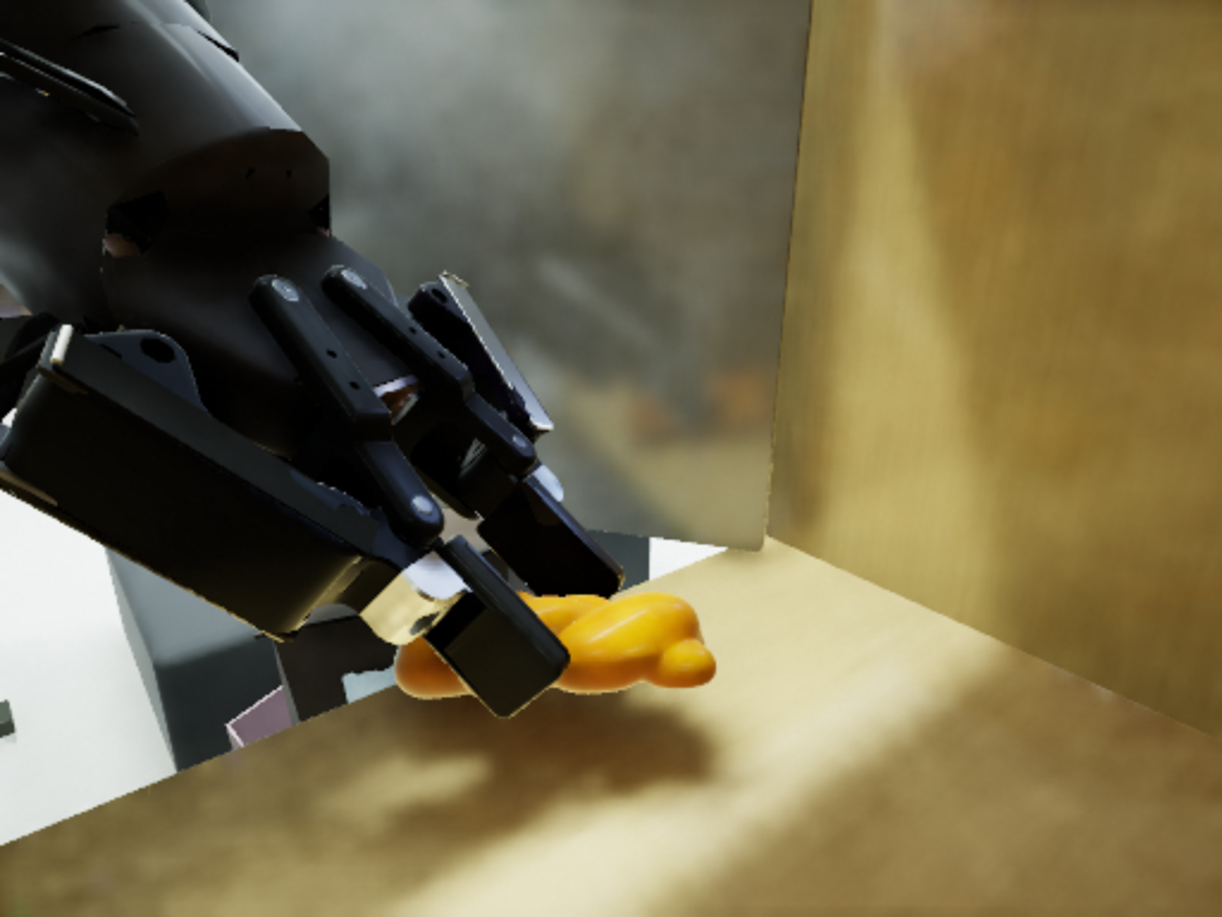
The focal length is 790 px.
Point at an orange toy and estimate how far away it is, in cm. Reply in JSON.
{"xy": [655, 631], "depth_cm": 17.3}
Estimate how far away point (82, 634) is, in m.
1.568
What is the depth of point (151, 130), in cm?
15.6
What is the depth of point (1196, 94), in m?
0.173
